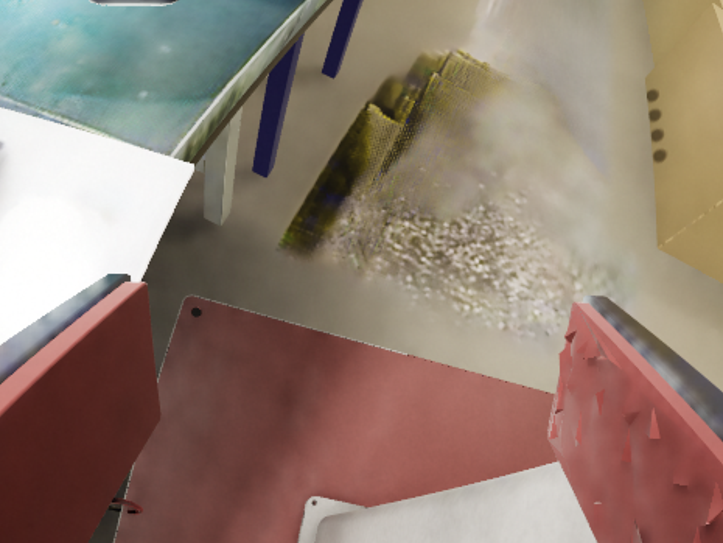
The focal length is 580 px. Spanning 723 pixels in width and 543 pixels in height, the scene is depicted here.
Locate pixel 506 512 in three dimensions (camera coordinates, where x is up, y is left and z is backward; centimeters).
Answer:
(-9.5, -5.8, -21.1)

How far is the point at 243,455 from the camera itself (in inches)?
24.38

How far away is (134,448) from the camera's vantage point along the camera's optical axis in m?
0.069

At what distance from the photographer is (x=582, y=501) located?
62 millimetres

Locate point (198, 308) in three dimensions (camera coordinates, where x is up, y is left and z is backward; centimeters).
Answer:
(-4.3, 19.8, -68.2)

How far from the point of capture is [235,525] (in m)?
0.582

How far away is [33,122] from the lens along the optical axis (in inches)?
11.21

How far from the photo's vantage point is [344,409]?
26.47 inches

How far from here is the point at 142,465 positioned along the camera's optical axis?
584 millimetres

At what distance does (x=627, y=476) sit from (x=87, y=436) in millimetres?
57

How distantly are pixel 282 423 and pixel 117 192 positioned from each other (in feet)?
1.405

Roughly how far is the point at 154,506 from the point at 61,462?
1.981 feet

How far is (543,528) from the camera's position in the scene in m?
0.181

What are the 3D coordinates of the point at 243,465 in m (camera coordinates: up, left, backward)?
(-0.216, 0.134, -0.614)

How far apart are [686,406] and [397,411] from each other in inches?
26.05

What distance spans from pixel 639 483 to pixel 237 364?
2.118 ft

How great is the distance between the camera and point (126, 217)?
274 millimetres
